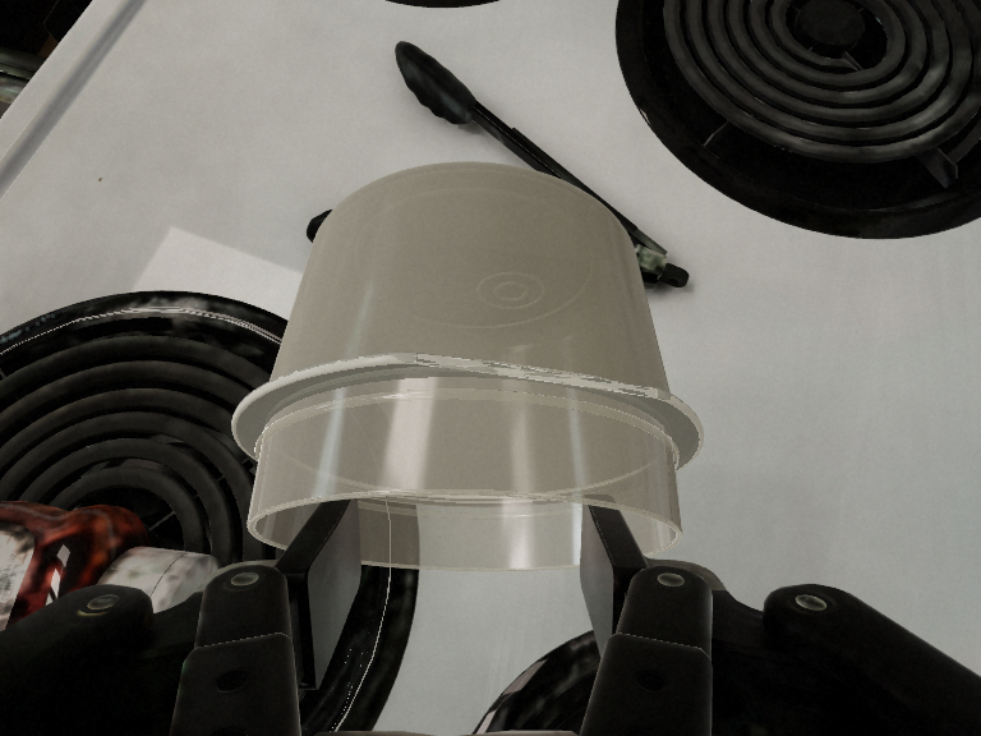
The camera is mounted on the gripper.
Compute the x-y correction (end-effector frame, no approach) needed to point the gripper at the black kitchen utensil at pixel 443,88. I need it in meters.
Shift it 0.018 m to the left and 0.143 m up.
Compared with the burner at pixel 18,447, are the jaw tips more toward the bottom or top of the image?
The jaw tips are nearer the bottom of the image than the burner at pixel 18,447.
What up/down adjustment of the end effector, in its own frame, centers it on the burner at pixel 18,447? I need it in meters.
The gripper's vertical error to the burner at pixel 18,447, expressed in its own frame, is 0.018 m down.
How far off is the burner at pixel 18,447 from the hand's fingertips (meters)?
Close to 0.229 m.
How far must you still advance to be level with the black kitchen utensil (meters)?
0.187 m or so.
